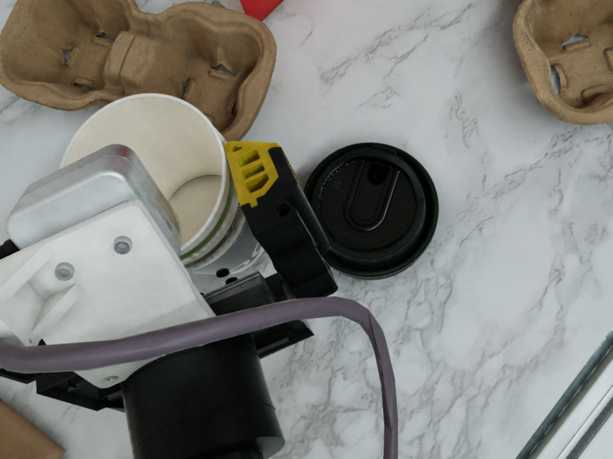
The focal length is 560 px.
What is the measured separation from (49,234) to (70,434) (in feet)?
0.95

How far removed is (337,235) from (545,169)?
6.23 inches

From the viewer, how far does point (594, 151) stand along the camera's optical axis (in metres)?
0.38

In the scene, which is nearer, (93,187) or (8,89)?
(93,187)

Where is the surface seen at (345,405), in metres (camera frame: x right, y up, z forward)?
(0.027, -0.120, 0.378)

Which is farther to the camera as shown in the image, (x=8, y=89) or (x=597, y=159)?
(x=8, y=89)

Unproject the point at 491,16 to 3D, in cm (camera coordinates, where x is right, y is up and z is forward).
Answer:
(13.8, 15.9, 41.5)

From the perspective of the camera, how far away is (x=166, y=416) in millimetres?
198

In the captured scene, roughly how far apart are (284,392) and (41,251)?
253 millimetres

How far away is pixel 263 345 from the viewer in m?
0.25

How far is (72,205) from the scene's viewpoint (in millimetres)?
169

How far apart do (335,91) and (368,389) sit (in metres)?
0.22

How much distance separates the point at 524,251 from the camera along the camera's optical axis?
379 millimetres

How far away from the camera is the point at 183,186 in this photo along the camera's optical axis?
37.9 centimetres

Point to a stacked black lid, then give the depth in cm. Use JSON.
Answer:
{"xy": [388, 217], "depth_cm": 34.6}

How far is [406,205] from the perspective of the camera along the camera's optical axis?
13.63 inches

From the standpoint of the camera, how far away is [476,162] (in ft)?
1.30

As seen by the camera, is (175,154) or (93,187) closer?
(93,187)
